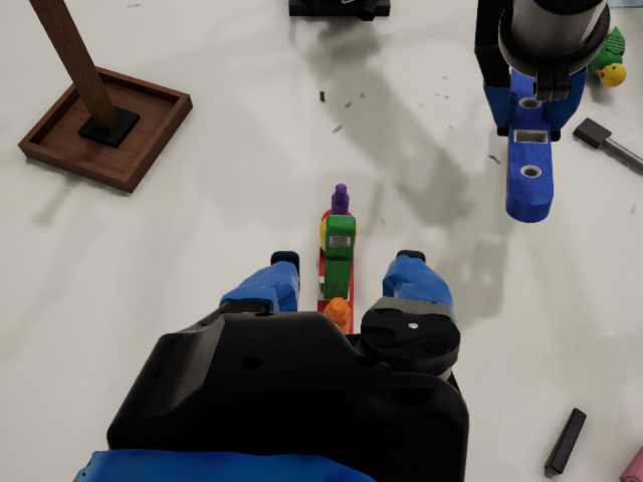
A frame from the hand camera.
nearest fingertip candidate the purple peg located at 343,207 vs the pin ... purple peg
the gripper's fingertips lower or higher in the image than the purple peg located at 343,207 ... lower
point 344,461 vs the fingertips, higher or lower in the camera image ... lower
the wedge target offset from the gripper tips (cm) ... right: 14.6; down: 13.9; forward: 7.5
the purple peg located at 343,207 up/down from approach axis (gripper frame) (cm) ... down: 1.4
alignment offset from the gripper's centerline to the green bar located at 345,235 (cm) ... right: 1.0; down: 1.6
